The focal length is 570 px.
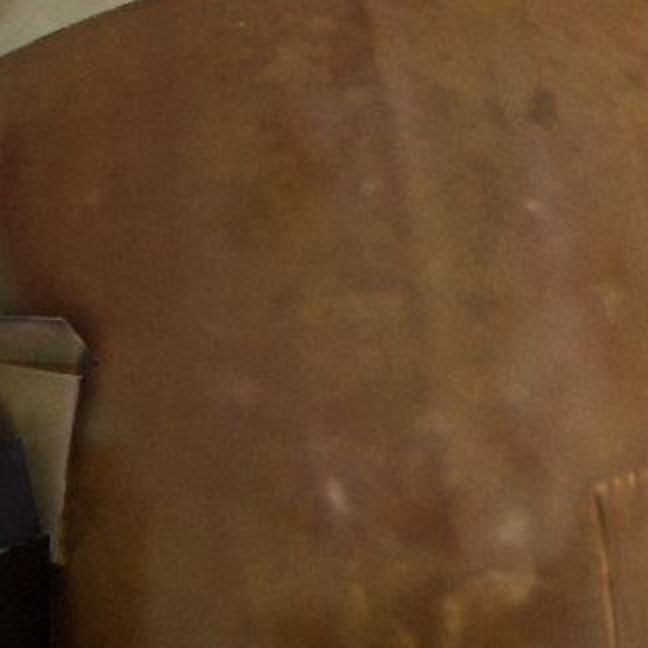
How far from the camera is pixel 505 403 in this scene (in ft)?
0.438

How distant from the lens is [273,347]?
5.62 inches

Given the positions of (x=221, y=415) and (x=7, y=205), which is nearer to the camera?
(x=221, y=415)

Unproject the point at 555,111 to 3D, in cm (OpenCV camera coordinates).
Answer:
(6.4, -6.3, 14.6)

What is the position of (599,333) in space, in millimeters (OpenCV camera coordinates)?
(70, 1, 133)

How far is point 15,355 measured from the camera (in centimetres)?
15.0

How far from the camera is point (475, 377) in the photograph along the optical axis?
135 mm

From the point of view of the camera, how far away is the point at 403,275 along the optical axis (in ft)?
0.466

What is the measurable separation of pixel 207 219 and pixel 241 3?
77 mm

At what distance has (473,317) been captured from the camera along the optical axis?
138 millimetres

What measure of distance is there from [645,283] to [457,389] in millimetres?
60

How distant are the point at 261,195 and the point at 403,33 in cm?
6.6

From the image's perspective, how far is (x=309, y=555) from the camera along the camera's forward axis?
13.3cm

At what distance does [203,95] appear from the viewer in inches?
6.26

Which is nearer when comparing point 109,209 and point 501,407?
point 501,407

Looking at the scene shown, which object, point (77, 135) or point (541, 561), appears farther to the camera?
point (77, 135)

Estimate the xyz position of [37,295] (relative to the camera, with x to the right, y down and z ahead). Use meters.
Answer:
(-0.086, -0.011, 0.155)

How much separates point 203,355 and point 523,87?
0.382 feet

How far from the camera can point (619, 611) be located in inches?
4.71

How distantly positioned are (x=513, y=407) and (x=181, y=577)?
0.097 metres

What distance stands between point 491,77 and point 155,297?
0.113 meters
